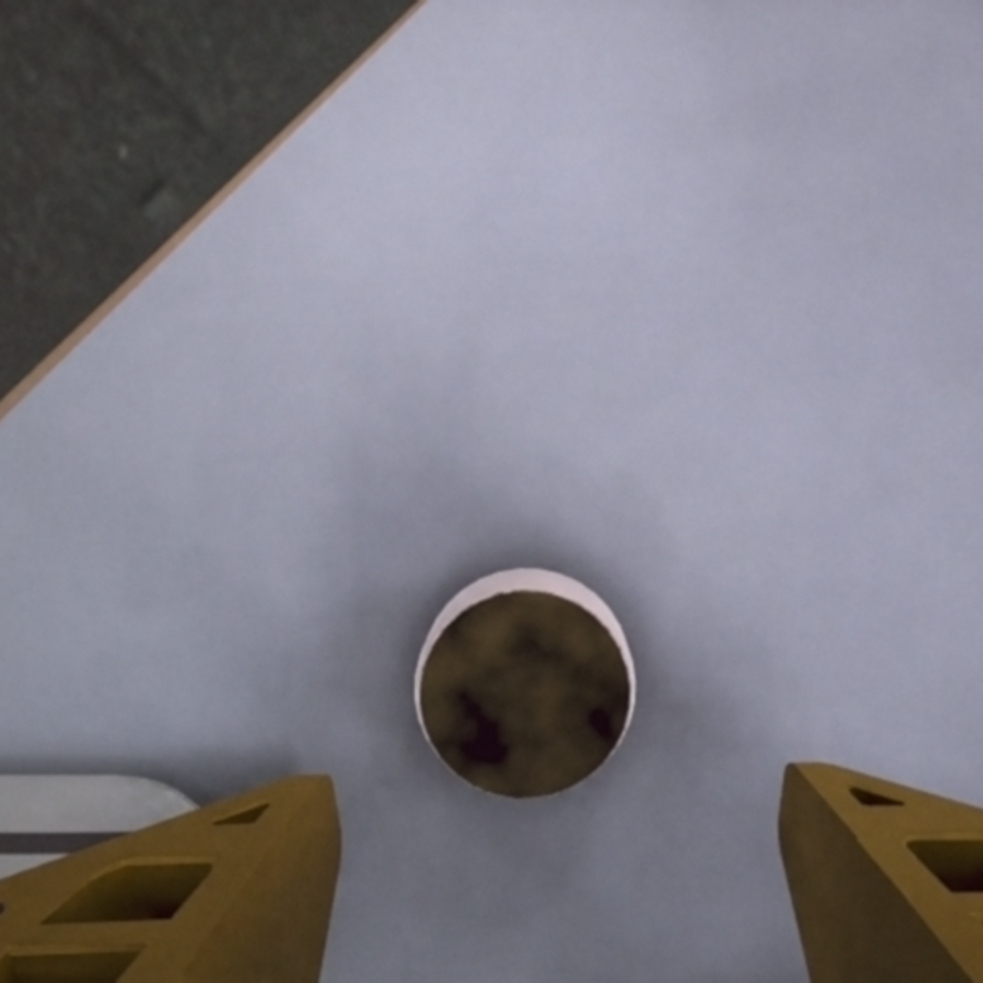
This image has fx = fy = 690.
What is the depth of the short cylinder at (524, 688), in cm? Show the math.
Actual size ≈ 3.6 cm
Edge pixels: (524, 568), (524, 798)
Apparent size = 798 - 568 = 230 px
Depth = focal length * actual size / apparent size = 690 * 3.6 / 230 = 10.8 cm
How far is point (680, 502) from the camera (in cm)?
12.2
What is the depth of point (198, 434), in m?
0.119
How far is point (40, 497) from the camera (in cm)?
11.8
